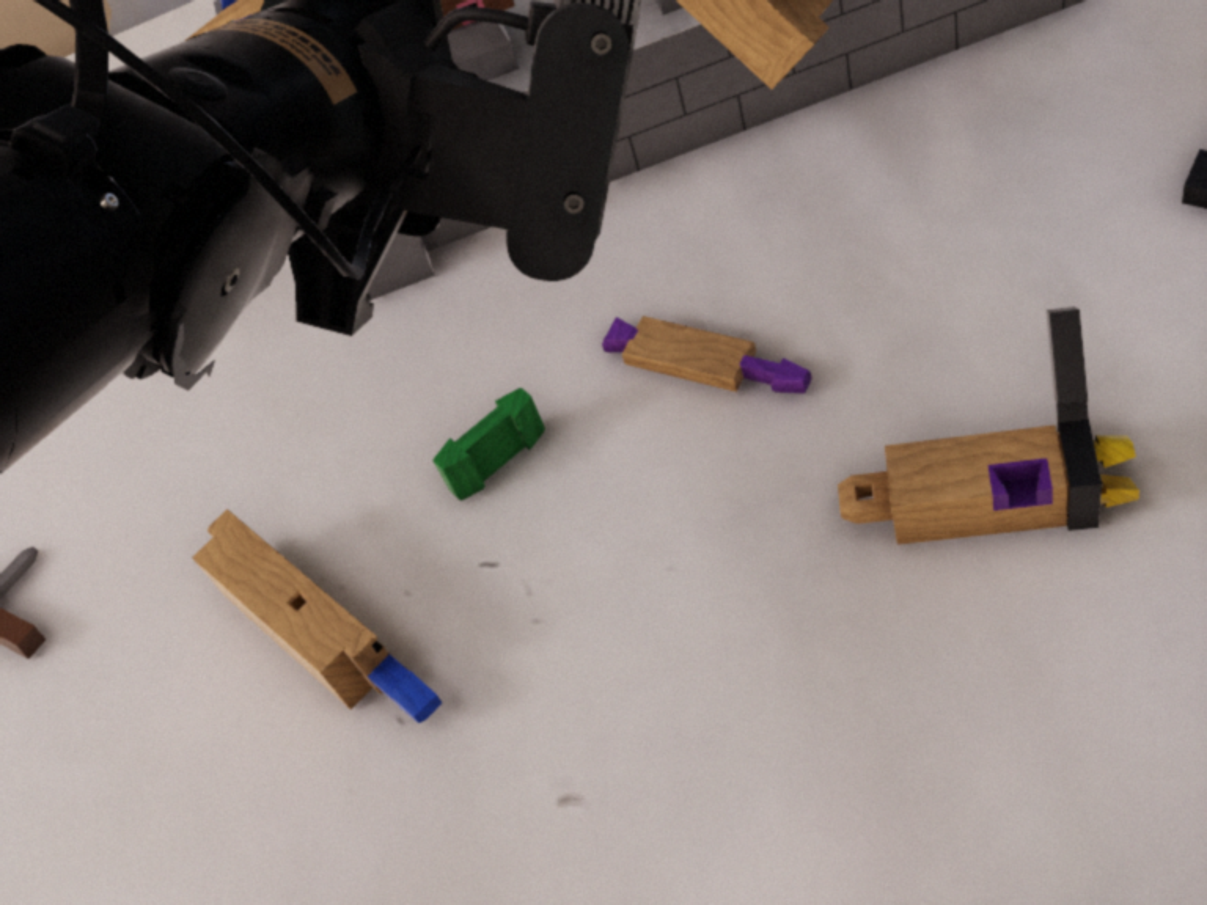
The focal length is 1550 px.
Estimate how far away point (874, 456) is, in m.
0.668
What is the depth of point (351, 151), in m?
0.407
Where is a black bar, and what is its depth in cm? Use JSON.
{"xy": [1061, 322], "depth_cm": 60.7}
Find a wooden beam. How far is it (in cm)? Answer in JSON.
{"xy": [230, 549], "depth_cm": 67.0}
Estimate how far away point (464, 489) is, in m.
0.695
